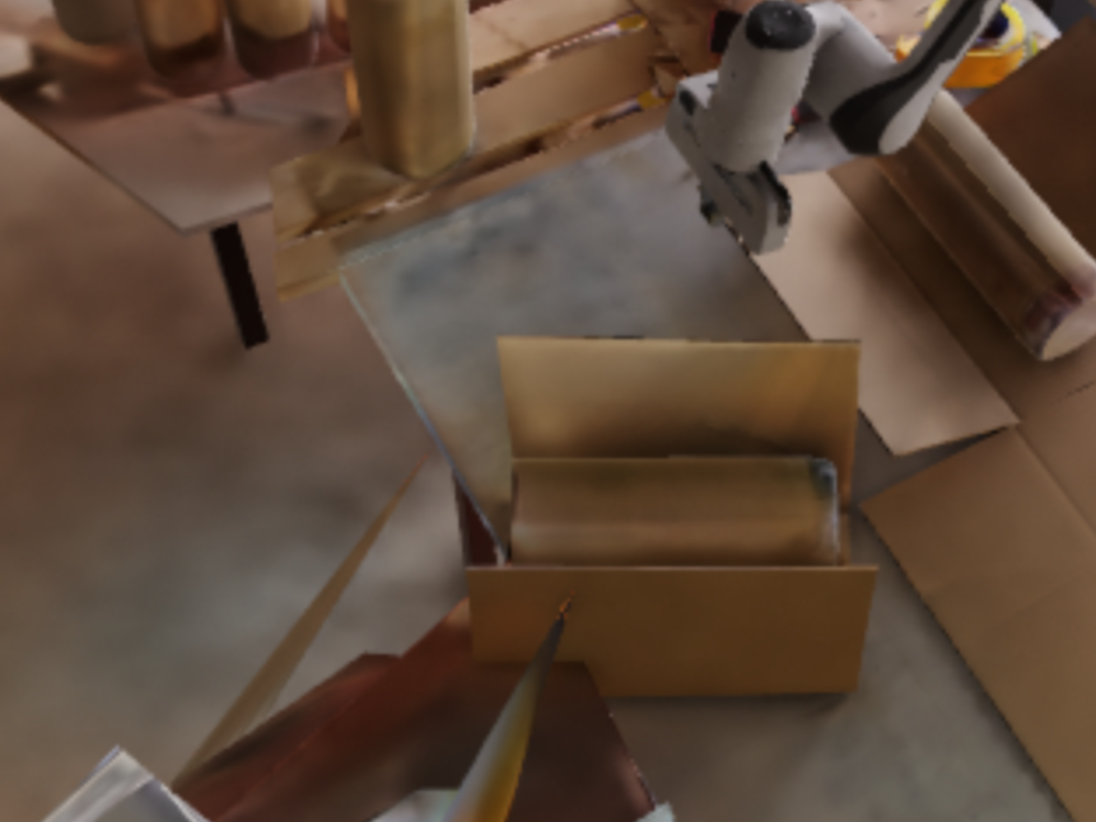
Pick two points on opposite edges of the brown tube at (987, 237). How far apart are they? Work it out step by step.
Actual size: about 11.9 cm
Opposite edges: (956, 265), (1037, 195)
Size in pixels = sqrt((1037 - 956)^2 + (265 - 195)^2) = 107 px
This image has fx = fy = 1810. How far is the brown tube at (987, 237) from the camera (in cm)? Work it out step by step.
Depth = focal length * actual size / size in pixels = 1810 * 11.9 / 107 = 201.3 cm
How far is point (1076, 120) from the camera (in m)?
2.158
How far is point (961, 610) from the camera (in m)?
1.826
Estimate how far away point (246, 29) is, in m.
2.506
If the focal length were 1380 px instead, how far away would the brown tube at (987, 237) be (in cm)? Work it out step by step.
Depth = focal length * actual size / size in pixels = 1380 * 11.9 / 107 = 153.5 cm
